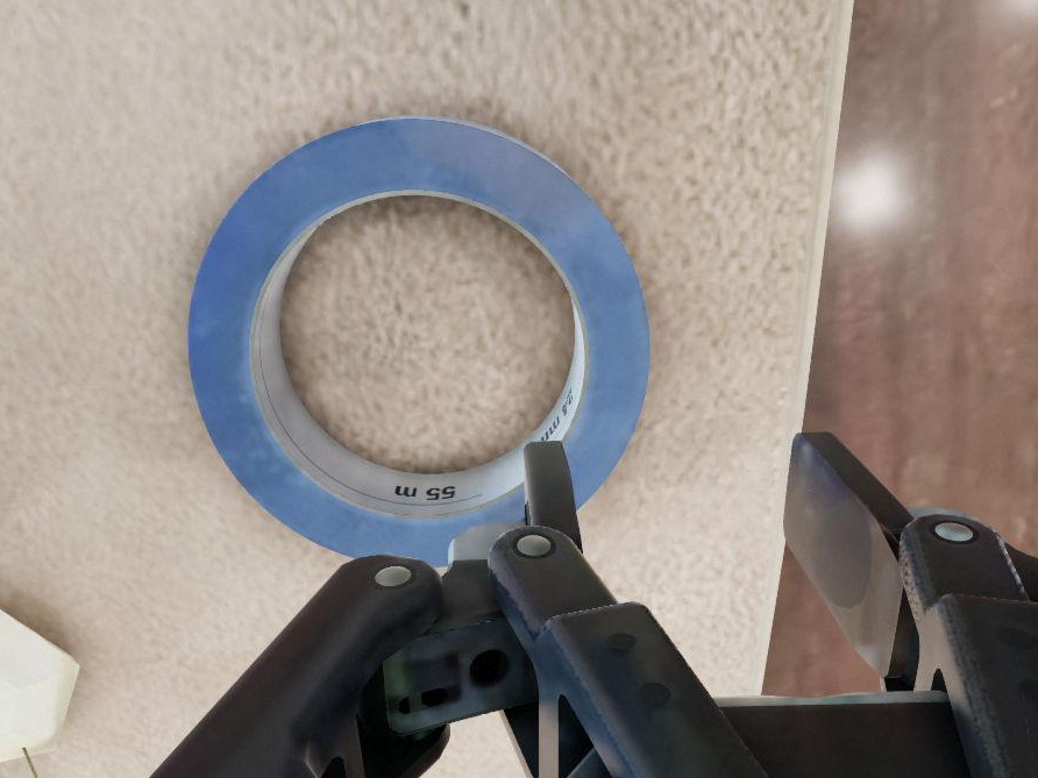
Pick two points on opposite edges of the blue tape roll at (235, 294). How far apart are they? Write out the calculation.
Physical size: about 10.8 cm
Edge pixels: (206, 428), (624, 247)
Apparent size = sqrt((624 - 206)^2 + (428 - 247)^2) = 456 px
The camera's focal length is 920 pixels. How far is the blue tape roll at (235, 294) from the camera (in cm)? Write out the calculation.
Depth = focal length * physical size / apparent size = 920 * 10.8 / 456 = 21.8 cm
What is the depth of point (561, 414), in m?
0.239
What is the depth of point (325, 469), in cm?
23.7
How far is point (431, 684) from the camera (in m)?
0.119
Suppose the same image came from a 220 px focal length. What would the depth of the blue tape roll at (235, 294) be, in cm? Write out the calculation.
Depth = focal length * physical size / apparent size = 220 * 10.8 / 456 = 5.2 cm
